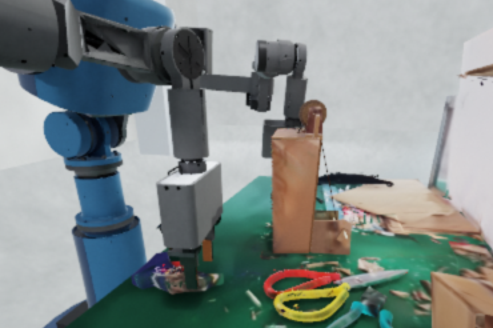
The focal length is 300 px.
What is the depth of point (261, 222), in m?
0.70
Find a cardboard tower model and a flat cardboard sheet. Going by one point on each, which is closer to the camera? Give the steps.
Cardboard tower model: at (304, 158), depth ~ 49.8 cm
Flat cardboard sheet: at (425, 202), depth ~ 82.0 cm
Depths: 49.8 < 82.0
Closer to the camera: cardboard tower model
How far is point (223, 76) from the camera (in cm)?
92.2
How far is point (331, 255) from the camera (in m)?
0.56
